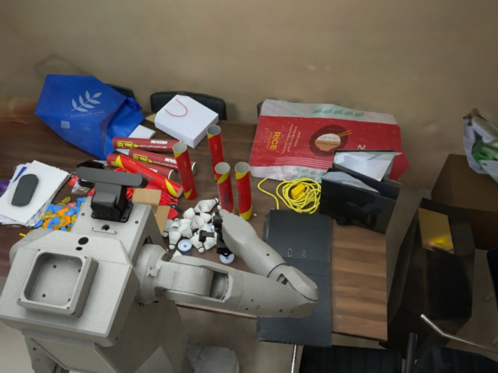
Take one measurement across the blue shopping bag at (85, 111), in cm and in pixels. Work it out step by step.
Real size ≈ 50.3 cm
Edges: (42, 88), (129, 135)
Apparent size = √((129 - 42)² + (135 - 88)²) = 99 px
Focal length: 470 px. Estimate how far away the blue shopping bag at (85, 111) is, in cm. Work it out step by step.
Depth = focal length × real size / apparent size = 470 × 50.3 / 99 = 238.8 cm
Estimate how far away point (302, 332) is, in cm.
176.1
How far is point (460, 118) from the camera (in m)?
2.548
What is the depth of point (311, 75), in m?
2.506
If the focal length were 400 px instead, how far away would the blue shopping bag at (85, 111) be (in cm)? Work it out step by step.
Depth = focal length × real size / apparent size = 400 × 50.3 / 99 = 203.2 cm
